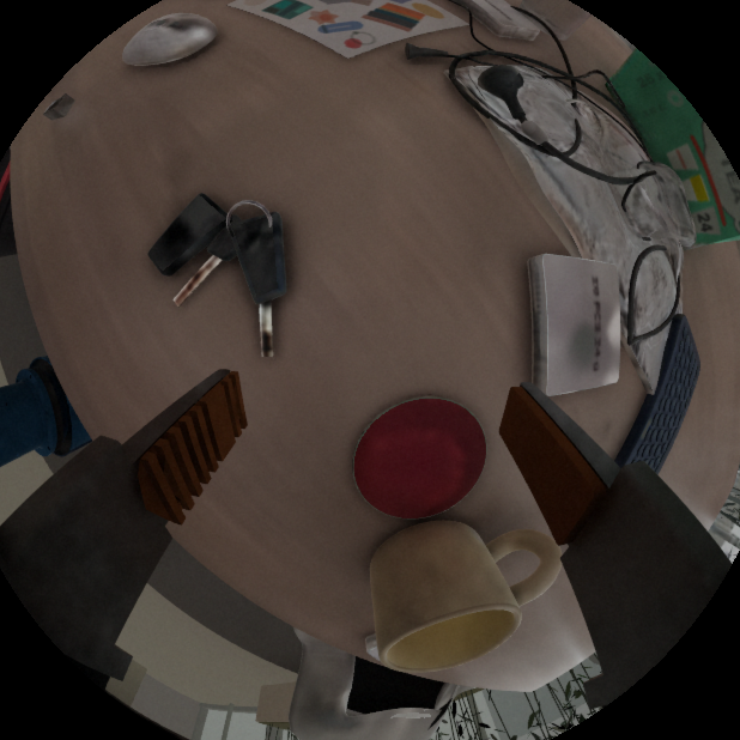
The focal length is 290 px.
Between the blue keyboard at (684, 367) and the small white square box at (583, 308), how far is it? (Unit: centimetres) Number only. 21.1
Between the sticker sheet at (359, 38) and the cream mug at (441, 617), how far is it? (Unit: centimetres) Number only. 39.8
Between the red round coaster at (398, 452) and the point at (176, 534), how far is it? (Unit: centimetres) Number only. 20.4
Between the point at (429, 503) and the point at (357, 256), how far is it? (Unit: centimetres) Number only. 16.7
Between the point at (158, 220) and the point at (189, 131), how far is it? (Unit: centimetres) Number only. 7.6
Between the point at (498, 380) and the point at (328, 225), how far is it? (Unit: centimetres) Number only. 14.3
